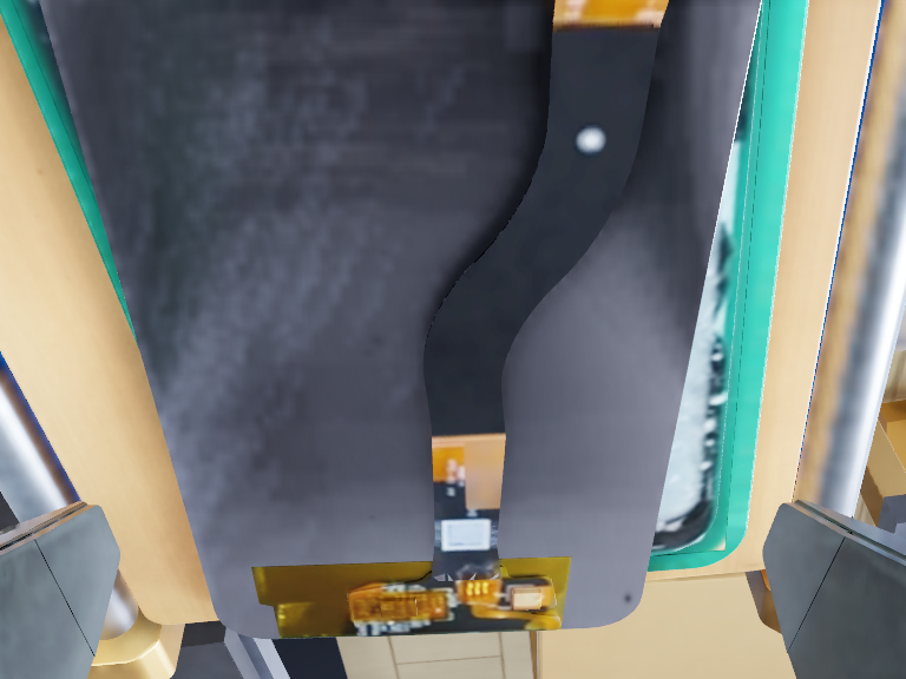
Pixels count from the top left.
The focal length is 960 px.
Would a 7cm advance of the TCP along its approach vector fall short of the surface at (276,663)? (Y/N) Y
how far to the surface at (119,473) from the fingertips 5.7cm.
how far in front of the tool tip is the surface at (814,358), along the approach About 2.4cm.
Give me the side offset to the surface at (814,358), measured from the fingertips. From here, 5.4cm right.
With respect to the gripper, is the surface at (276,663) located on the left or on the right? Left, as far as I can tell.
